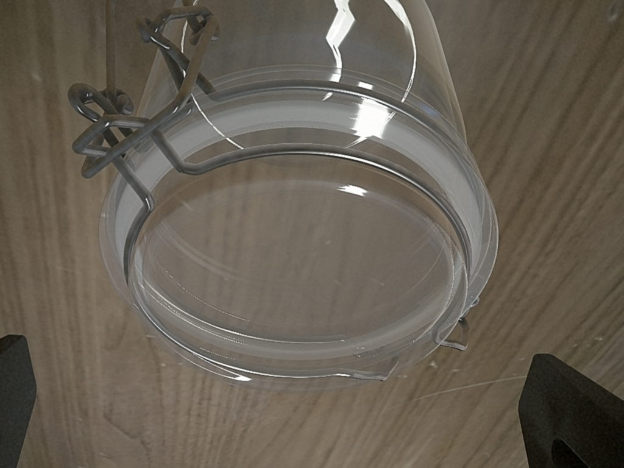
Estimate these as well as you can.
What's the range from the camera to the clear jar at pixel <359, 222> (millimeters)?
111 millimeters

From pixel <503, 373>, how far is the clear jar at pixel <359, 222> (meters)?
0.223 meters

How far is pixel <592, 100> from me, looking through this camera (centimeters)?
19.9 centimeters

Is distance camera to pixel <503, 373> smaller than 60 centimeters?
yes

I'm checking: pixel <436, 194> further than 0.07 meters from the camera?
yes

